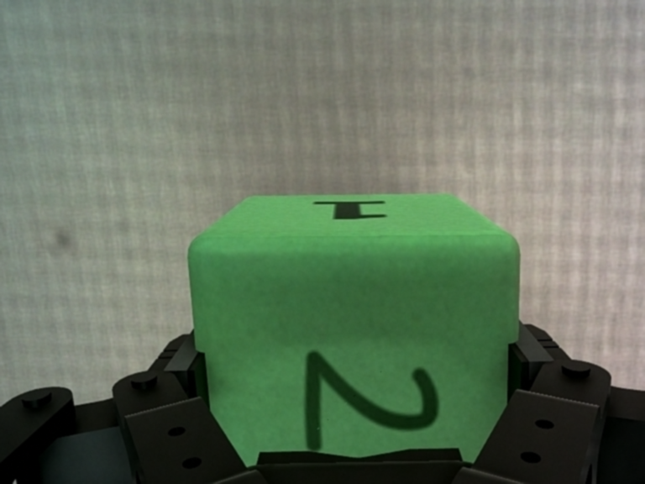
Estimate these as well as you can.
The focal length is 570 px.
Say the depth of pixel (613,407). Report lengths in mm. 103 mm.
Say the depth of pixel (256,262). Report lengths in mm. 121 mm.
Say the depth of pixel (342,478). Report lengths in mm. 80 mm.
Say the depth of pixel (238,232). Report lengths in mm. 125 mm.
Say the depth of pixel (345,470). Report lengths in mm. 82 mm.
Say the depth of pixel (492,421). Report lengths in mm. 127 mm.
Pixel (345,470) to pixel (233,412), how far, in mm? 53 mm.
